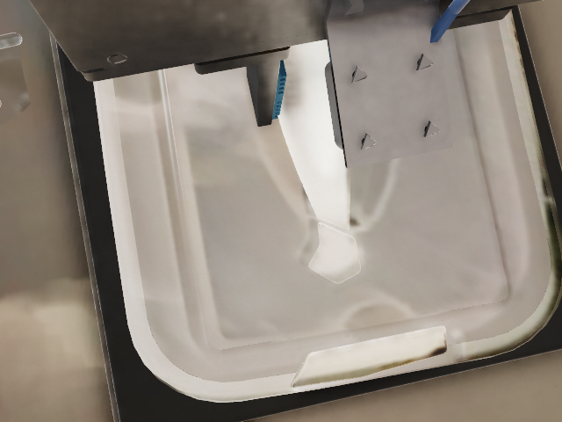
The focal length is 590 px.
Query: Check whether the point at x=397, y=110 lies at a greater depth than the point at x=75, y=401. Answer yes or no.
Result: No
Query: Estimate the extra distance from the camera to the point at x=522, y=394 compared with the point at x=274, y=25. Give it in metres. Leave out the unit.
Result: 0.132
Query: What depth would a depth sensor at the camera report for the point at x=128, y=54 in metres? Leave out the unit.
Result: 0.133
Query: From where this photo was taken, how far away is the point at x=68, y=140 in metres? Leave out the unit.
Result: 0.257
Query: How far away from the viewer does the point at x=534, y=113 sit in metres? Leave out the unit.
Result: 0.264
